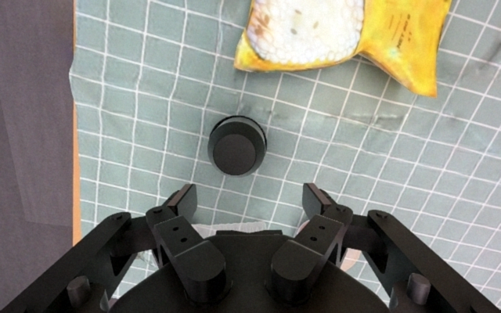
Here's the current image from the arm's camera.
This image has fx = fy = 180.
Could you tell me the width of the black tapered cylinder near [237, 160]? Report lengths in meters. 0.07
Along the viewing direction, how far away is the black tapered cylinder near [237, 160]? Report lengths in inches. 8
